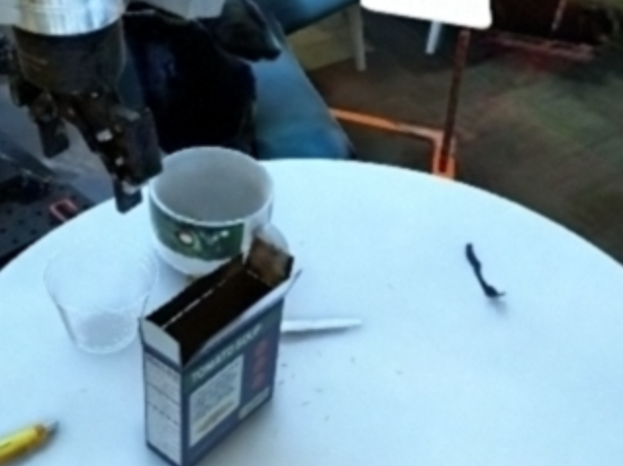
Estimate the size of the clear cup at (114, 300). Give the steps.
True size ≈ 10.0 cm
Opposite edges: (80, 239), (134, 336)
Apparent size = √((134 - 80)² + (336 - 239)²) = 111 px
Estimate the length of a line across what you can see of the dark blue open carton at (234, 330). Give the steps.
True size ≈ 16.5 cm
Opposite edges: (145, 411), (303, 269)
Apparent size = √((303 - 145)² + (411 - 269)²) = 212 px
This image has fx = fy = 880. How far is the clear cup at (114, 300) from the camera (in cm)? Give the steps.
Depth = focal length × true size / apparent size = 880 × 10.0 / 111 = 79.3 cm
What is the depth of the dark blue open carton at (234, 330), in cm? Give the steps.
Depth = focal length × true size / apparent size = 880 × 16.5 / 212 = 68.5 cm
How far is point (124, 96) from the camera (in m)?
2.156
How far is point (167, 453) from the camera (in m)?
0.701
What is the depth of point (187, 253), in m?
0.827
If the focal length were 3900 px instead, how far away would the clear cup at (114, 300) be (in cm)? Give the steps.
Depth = focal length × true size / apparent size = 3900 × 10.0 / 111 = 351.4 cm
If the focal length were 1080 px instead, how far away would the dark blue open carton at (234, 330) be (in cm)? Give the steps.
Depth = focal length × true size / apparent size = 1080 × 16.5 / 212 = 84.1 cm
